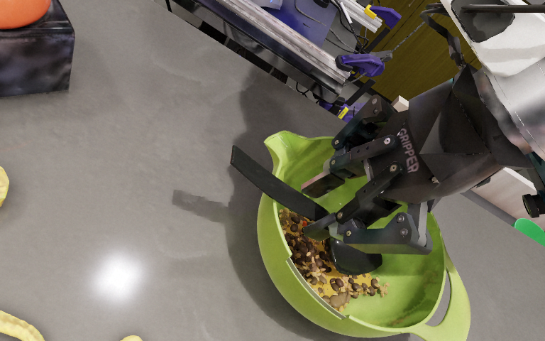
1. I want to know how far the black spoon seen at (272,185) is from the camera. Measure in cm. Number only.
32.0
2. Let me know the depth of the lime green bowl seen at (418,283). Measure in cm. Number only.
39.1
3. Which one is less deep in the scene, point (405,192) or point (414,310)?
point (405,192)
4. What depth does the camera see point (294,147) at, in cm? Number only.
38.8
